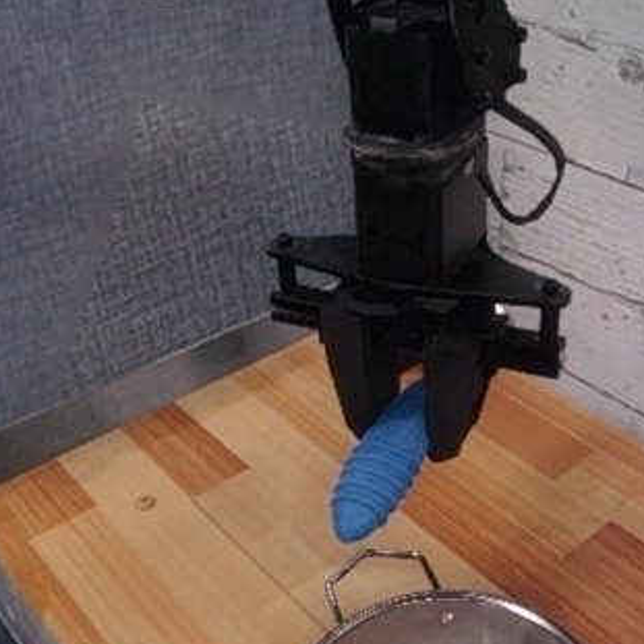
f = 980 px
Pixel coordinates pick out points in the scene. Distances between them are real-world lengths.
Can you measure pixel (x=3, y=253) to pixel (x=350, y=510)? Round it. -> about 22 cm
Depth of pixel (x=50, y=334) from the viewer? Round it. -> about 46 cm
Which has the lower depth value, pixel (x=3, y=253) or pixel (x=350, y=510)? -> pixel (x=350, y=510)
